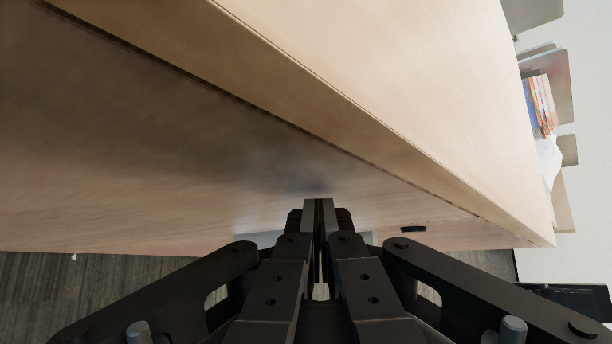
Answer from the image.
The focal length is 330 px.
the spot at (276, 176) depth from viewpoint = 5.3 inches.
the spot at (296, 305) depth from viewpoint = 3.0 inches.
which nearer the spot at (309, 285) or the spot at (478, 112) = The spot at (309, 285).
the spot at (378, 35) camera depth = 3.7 inches.
